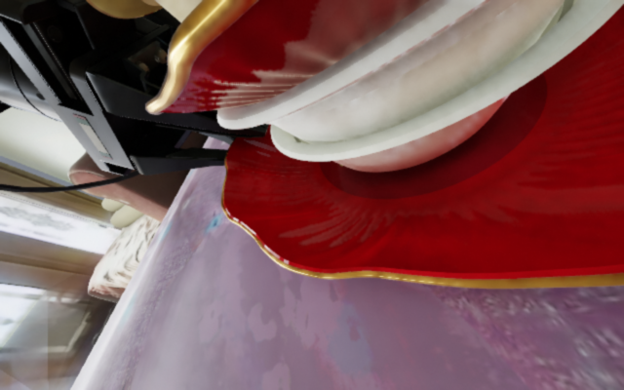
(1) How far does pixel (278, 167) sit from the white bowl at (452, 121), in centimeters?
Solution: Roughly 11.0 centimeters
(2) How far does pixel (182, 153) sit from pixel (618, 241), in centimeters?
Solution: Roughly 17.1 centimeters
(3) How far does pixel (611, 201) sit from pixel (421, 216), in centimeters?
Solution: Roughly 4.3 centimeters
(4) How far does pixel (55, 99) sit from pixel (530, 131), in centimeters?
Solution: Roughly 21.4 centimeters
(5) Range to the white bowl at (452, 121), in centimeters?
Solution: Roughly 4.8 centimeters
